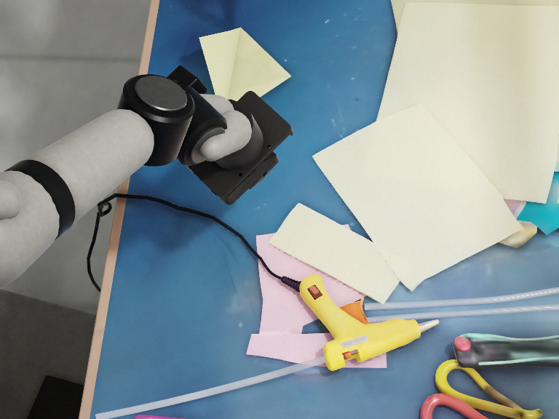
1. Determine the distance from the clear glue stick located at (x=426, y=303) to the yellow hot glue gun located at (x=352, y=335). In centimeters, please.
10
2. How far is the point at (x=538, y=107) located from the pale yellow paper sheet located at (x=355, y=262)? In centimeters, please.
30
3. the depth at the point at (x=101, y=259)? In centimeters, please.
209
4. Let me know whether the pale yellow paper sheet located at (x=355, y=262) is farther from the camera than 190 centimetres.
No
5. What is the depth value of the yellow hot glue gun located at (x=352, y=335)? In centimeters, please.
113
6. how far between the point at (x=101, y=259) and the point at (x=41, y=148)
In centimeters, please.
30
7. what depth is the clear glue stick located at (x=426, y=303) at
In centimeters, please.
117
